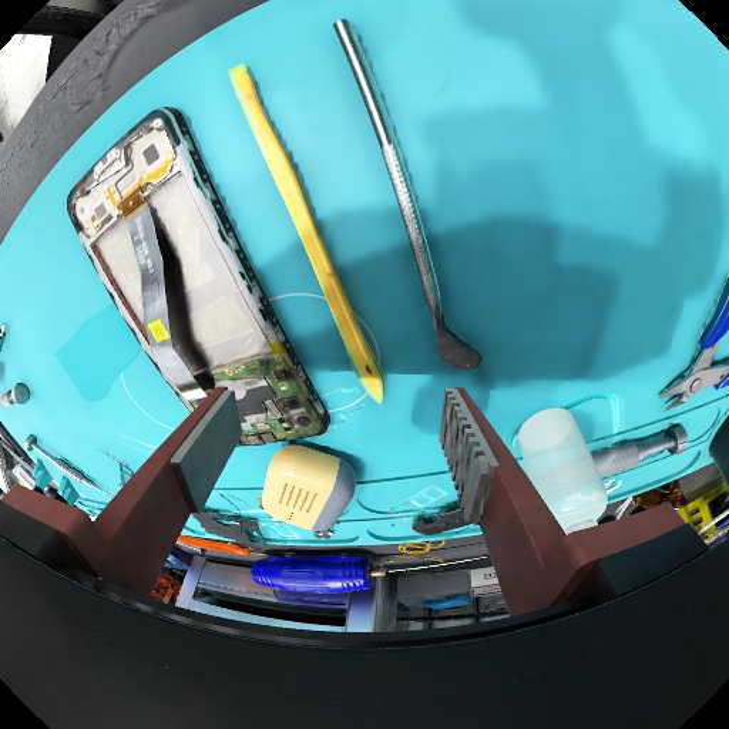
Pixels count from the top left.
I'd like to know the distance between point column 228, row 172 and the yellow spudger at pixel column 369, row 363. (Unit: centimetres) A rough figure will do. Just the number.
9

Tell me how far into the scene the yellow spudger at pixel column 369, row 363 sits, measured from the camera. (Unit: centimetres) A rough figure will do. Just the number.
13

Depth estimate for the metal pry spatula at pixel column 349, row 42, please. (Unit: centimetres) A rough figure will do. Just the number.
6

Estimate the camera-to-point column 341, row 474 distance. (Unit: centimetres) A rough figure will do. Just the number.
16

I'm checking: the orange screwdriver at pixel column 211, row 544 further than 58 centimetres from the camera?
No

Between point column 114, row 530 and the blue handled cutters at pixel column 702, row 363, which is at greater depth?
blue handled cutters at pixel column 702, row 363

